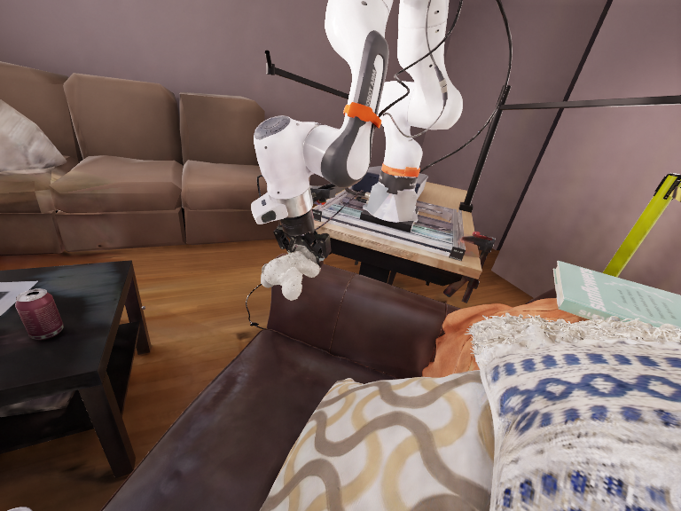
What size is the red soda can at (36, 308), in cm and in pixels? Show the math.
Actual size ≈ 13.0 cm
Edge pixels: (29, 290), (49, 337)
Size in the image = √((49 − 29)² + (337 − 290)²) = 51 px
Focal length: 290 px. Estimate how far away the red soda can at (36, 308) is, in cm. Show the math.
Depth = focal length × actual size ÷ size in the image = 290 × 13.0 ÷ 51 = 73.9 cm
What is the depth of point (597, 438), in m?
0.24
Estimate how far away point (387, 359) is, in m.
0.81
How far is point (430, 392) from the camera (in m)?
0.42
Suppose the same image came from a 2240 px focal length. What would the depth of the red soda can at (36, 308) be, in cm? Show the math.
Depth = focal length × actual size ÷ size in the image = 2240 × 13.0 ÷ 51 = 571.0 cm
